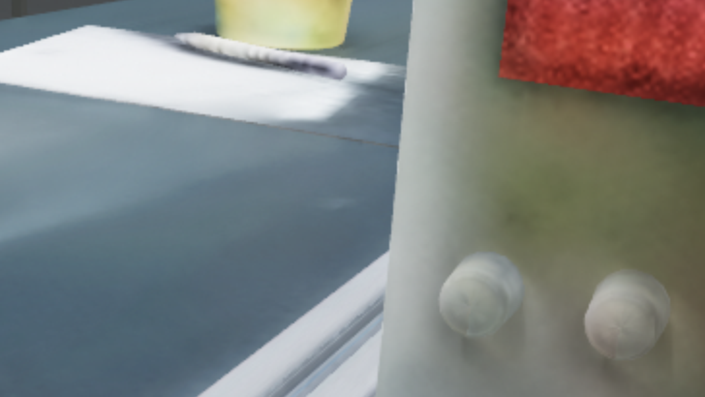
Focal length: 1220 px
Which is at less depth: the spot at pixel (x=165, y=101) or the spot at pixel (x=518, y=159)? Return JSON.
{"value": "spot at pixel (x=518, y=159)"}

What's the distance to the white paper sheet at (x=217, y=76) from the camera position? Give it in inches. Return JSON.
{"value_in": 27.9}

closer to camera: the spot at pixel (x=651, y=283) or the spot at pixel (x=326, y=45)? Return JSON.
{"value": "spot at pixel (x=651, y=283)"}

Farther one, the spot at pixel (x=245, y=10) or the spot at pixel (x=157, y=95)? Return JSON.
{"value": "spot at pixel (x=245, y=10)"}

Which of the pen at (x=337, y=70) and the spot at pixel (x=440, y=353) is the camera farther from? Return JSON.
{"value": "pen at (x=337, y=70)"}

